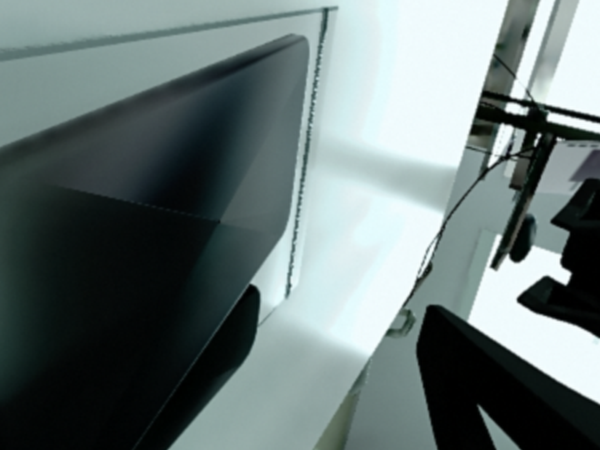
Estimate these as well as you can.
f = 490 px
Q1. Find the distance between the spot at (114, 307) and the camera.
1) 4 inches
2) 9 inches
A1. 1

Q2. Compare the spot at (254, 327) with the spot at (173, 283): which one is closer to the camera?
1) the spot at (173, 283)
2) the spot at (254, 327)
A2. 1

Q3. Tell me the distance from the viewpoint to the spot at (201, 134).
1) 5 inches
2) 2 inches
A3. 1

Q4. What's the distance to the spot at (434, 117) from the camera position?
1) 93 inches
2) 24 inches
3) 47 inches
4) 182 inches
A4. 2

